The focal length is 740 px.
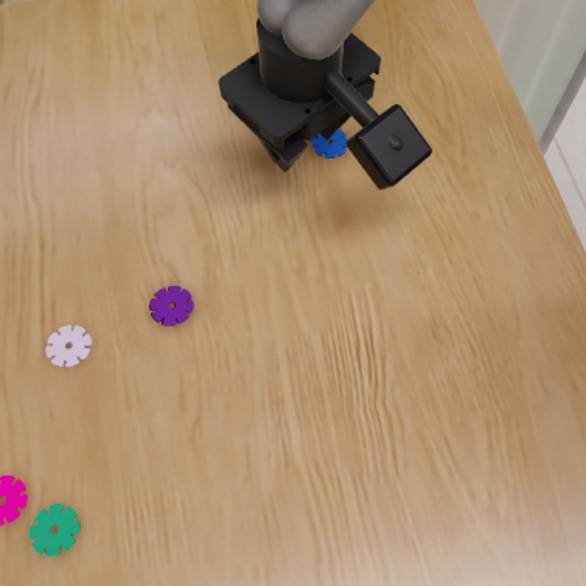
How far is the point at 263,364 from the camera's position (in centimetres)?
57.5

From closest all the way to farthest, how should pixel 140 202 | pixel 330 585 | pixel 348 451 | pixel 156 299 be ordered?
1. pixel 330 585
2. pixel 348 451
3. pixel 156 299
4. pixel 140 202

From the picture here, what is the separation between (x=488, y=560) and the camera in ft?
1.702

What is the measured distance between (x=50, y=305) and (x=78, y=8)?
0.305 m

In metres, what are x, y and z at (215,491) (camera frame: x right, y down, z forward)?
(-0.053, 0.139, 0.541)

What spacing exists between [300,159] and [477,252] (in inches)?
6.87

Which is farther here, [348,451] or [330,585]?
[348,451]

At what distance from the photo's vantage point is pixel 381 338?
0.582m

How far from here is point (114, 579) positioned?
52.2cm

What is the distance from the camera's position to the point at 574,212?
1.455 meters

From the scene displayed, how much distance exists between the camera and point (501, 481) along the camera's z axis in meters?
0.538

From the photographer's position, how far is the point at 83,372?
1.890 ft

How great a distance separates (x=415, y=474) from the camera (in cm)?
54.2

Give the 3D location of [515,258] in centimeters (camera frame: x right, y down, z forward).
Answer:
(18.7, -2.9, 60.6)

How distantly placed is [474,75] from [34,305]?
1.435 ft

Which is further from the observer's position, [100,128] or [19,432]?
[100,128]

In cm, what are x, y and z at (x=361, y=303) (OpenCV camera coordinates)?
(5.6, 0.8, 59.3)

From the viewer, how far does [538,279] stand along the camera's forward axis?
59.8 centimetres

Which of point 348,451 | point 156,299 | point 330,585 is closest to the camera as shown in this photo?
point 330,585

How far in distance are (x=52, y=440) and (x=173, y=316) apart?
0.397 ft

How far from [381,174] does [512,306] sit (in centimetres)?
18.8

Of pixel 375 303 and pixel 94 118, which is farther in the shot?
pixel 94 118

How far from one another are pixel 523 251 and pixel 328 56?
0.252 metres
